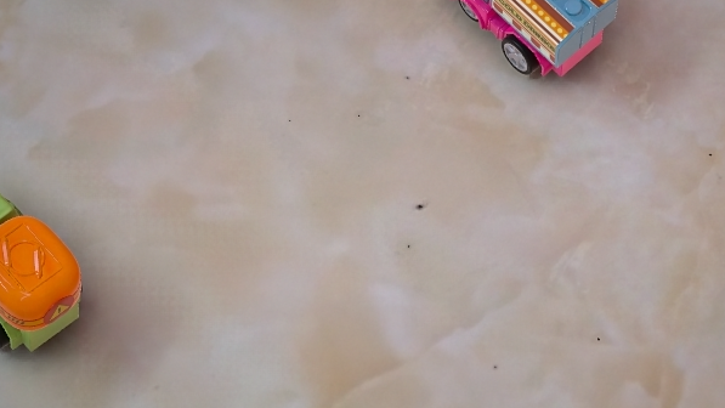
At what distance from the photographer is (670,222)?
1.33m

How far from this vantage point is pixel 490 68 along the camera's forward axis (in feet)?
4.44

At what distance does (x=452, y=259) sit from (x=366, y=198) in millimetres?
32

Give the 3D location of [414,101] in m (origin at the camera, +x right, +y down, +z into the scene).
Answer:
(0.016, -0.031, 1.347)

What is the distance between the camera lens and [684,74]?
4.453 feet

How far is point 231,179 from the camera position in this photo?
4.368 ft

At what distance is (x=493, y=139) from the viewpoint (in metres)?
1.34

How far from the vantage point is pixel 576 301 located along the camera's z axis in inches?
51.95

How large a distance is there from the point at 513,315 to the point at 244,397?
3.28 inches

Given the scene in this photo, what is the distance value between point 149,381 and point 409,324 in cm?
7.8

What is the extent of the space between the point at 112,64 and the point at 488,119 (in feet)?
0.37

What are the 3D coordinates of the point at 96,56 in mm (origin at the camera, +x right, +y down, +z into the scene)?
(-80, -44, 1348)

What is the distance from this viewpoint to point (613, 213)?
4.376 feet

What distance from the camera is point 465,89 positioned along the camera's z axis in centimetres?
135.0

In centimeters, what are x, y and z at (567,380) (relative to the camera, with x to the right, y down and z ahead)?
(6.0, 5.1, 130.7)

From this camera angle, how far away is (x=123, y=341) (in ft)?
4.28
